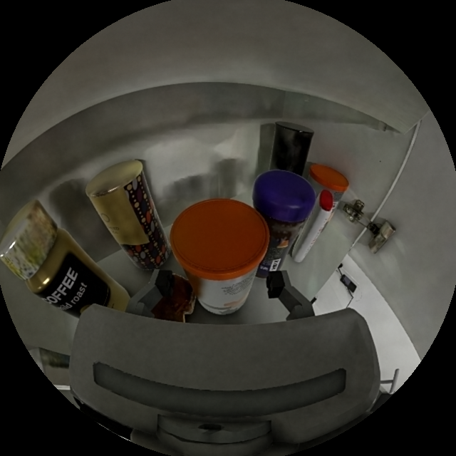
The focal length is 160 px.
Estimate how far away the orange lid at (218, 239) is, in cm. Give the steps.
True size ≈ 7.3 cm
Endpoints: (169, 239), (269, 239)
Apparent size = 269 − 169 = 100 px
Distance from the camera = focal length × true size / apparent size = 160 × 7.3 / 100 = 11.7 cm
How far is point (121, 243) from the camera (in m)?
0.18
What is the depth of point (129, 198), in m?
0.15
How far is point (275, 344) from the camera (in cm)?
6.8
